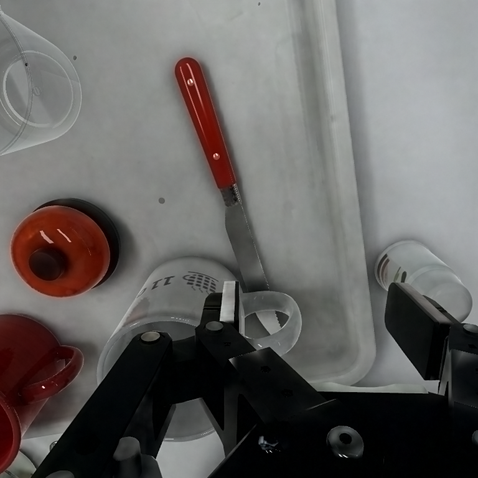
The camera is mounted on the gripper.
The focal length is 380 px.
Horizontal alignment with the point at (218, 30) requires moving which way, left or right? Tell me briefly.

Left.

Is the red handled knife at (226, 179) located on the left relative to the gripper in this image? Return a boolean.

true

With depth held fixed, what translation aligns the gripper with the point at (4, 476)? Answer in centimeters. No need to be exact. Answer in a sentence.

23 cm left and 21 cm down should do it.

Is the orange kitchen timer right of the gripper or left of it? Tell me briefly.

Hmm, left.

Looking at this photo, what's the depth of the red handled knife? Answer in centimeters. No need to be exact. Tell me briefly.

Looks like 26 cm.

